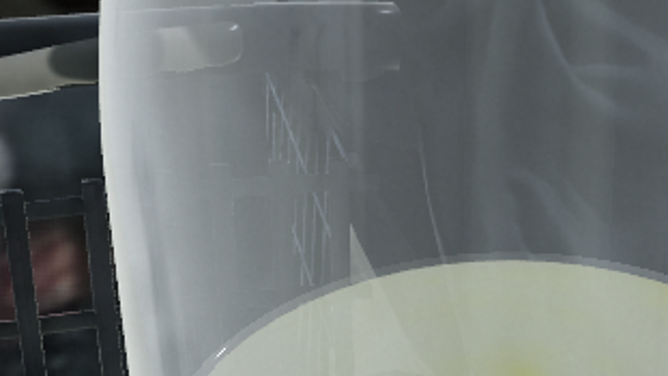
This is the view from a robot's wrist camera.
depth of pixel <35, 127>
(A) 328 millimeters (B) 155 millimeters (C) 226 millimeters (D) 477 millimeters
A
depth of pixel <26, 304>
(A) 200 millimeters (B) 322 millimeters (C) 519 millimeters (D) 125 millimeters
B
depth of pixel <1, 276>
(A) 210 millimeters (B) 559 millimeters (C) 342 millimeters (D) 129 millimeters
C
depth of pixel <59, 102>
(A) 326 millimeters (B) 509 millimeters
A
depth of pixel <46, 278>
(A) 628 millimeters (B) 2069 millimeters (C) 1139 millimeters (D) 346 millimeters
D
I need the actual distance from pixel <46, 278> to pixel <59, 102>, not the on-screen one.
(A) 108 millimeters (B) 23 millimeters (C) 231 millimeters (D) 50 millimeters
D
